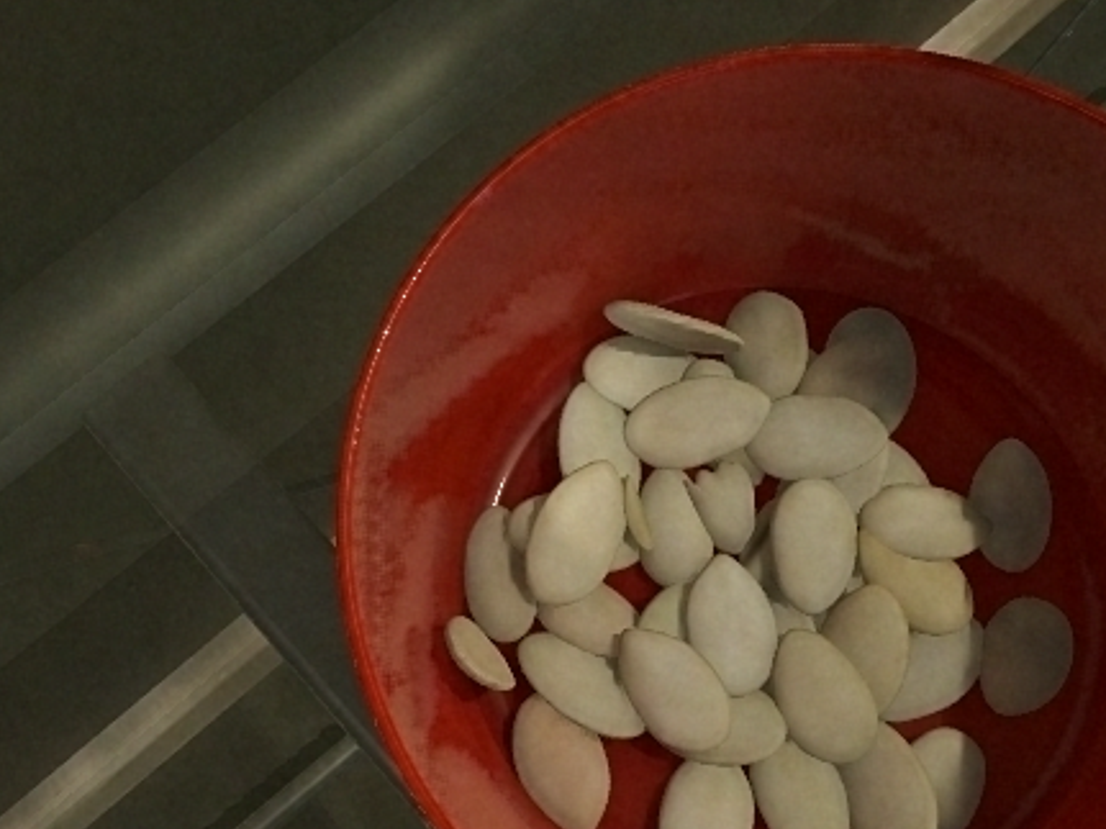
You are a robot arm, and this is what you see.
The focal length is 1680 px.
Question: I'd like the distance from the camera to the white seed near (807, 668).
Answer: 225 millimeters.

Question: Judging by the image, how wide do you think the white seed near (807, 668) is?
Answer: 12 millimeters.

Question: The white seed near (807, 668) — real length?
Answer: 19 millimeters.

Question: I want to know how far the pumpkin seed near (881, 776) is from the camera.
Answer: 223 millimeters.

